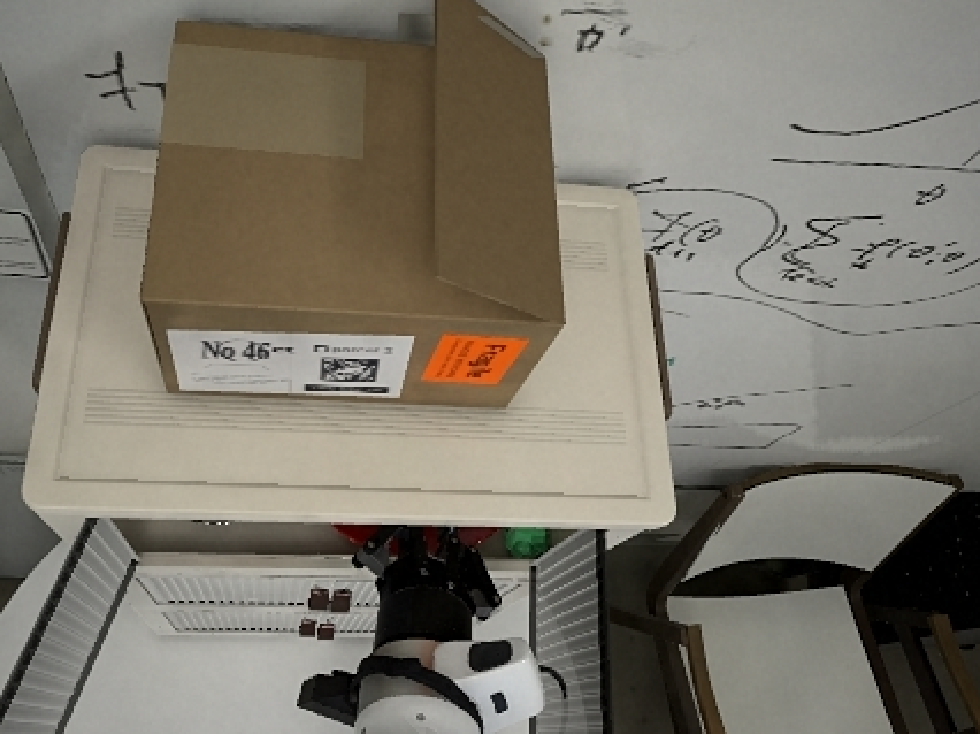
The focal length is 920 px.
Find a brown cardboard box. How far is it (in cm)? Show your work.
Location: (406, 173)
Edge pixels: (154, 176), (556, 194)
Size in the image = √((556 - 154)² + (194 - 176)²) = 402 px
Actual size ≈ 25.2 cm
Distance = focal length × actual size / size in the image = 920 × 25.2 / 402 = 57.7 cm
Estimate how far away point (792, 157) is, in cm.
78.7
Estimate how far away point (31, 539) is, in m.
1.861
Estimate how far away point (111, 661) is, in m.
1.338
